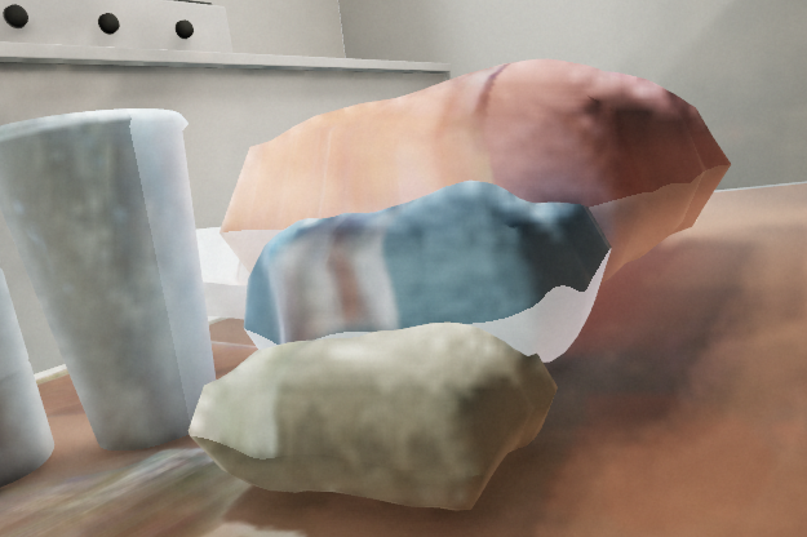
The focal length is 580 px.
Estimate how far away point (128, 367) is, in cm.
20.5
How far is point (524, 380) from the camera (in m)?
0.152
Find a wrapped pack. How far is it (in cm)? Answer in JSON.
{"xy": [398, 405], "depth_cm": 13.2}
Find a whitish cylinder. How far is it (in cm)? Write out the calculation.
Position in the image: (119, 260)
Edges: (75, 112), (112, 450)
Span in pixels = sqrt((112 - 75)^2 + (450 - 112)^2) = 340 px
True span ≈ 11.8 cm
Depth = focal length * true span / span in pixels = 580 * 11.8 / 340 = 20.1 cm
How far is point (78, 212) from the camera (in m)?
0.188
